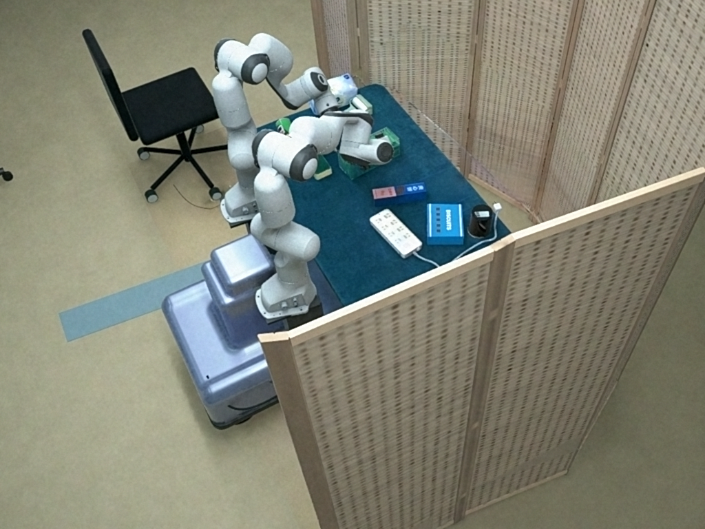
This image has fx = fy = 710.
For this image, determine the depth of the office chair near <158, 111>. About 3.70 m.
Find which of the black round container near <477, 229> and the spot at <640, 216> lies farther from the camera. The black round container near <477, 229>.
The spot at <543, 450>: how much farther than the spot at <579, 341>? About 0.62 m.
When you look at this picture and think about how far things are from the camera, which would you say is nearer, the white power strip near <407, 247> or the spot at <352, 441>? The spot at <352, 441>.
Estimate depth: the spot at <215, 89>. About 2.42 m.
